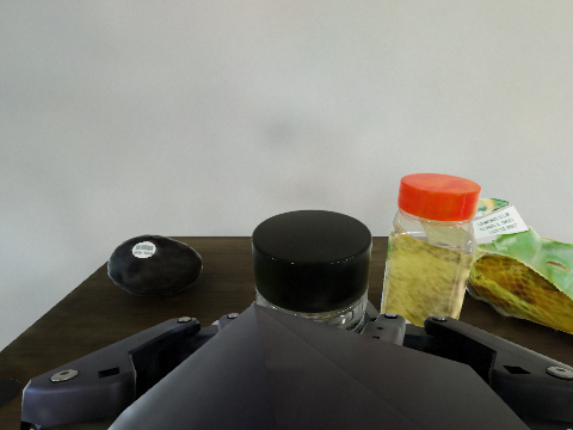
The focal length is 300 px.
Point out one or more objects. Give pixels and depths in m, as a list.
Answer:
- dark avocado (170, 270): 0.314 m

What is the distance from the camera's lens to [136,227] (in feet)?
2.00

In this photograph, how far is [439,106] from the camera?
485mm

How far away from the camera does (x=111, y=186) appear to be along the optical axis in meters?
0.58

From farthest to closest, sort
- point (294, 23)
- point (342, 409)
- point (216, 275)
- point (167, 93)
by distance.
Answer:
point (167, 93), point (294, 23), point (216, 275), point (342, 409)

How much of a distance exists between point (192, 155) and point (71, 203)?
257 millimetres

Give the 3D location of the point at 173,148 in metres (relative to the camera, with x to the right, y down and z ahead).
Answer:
(-0.195, -0.116, 0.549)

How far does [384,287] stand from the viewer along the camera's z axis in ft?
0.75

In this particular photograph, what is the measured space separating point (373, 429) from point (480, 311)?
0.34 metres

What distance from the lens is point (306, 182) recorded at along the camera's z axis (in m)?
0.55

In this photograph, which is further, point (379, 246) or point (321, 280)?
point (379, 246)

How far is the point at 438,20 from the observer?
1.456 ft

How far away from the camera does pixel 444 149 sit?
50.8cm

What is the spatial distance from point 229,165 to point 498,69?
47.0 centimetres

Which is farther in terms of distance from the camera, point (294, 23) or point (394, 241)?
point (294, 23)

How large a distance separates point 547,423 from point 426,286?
5.84 inches

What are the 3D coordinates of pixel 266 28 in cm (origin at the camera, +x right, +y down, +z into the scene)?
(-2.8, -28.7, 47.0)

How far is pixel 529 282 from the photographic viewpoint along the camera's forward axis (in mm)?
273
